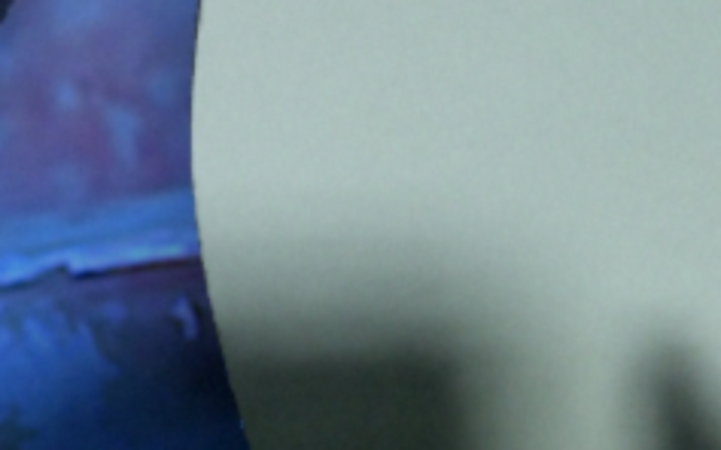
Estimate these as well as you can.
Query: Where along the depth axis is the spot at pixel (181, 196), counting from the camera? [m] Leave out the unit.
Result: 0.215
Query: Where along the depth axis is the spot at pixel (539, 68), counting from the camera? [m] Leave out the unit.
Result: 0.198
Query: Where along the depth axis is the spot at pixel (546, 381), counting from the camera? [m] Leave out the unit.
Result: 0.206
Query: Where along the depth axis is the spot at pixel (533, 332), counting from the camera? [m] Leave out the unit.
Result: 0.205
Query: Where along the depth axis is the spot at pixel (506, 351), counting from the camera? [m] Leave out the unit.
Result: 0.205
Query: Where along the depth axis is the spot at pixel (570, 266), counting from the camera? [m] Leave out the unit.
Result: 0.203
